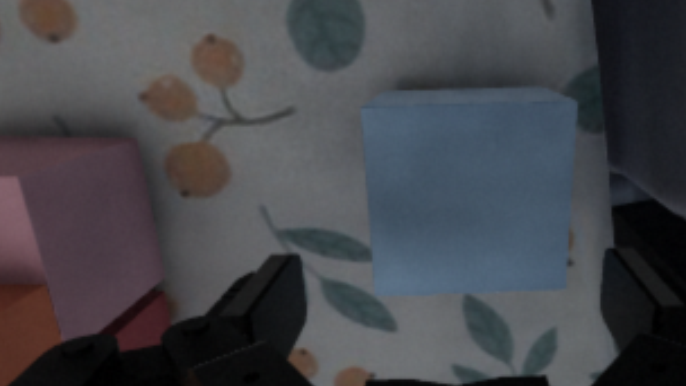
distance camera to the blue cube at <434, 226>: 0.177 m
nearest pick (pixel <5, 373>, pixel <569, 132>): pixel <569, 132>
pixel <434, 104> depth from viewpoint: 0.166 m
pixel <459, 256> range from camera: 0.179 m
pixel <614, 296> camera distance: 0.122 m
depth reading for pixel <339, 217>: 0.258 m
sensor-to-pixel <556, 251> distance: 0.171 m
